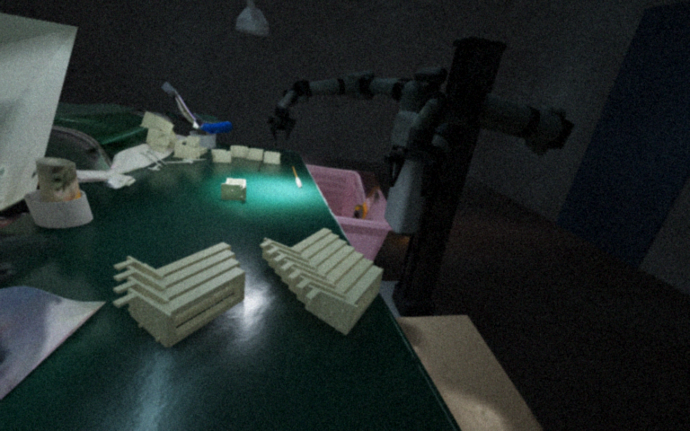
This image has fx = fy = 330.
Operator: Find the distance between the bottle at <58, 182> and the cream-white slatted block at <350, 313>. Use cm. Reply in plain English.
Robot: 55.3 centimetres
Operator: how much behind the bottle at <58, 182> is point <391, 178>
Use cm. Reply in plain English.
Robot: My estimate is 23.3 centimetres.
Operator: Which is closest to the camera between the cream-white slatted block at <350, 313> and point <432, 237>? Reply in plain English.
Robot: The cream-white slatted block at <350, 313>, I think.
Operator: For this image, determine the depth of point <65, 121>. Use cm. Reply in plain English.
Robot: I'd estimate 88.7 centimetres.
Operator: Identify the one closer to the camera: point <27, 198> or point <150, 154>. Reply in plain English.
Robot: I'd say point <27, 198>.
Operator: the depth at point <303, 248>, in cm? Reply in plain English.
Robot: Its depth is about 54.8 centimetres.
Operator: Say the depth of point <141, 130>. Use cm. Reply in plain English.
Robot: I'd say 107.8 centimetres.
